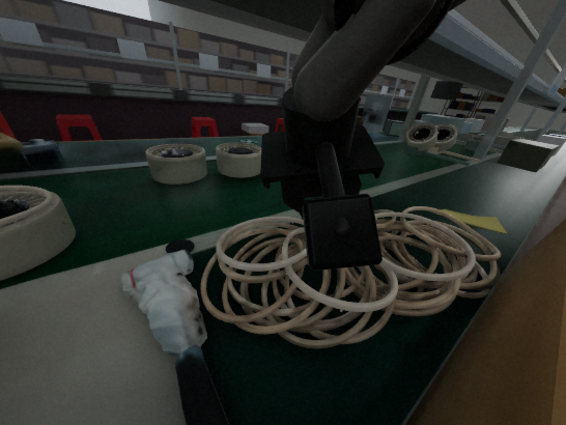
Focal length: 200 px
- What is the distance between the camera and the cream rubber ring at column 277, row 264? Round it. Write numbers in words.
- twenty-one centimetres
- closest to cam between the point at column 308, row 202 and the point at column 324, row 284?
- the point at column 308, row 202
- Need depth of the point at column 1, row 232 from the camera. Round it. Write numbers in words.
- twenty-six centimetres
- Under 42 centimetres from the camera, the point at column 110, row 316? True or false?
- true
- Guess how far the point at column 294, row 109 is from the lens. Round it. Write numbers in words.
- thirteen centimetres
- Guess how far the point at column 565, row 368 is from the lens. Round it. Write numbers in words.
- eleven centimetres
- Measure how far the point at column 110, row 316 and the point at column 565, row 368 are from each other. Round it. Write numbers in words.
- thirty-eight centimetres
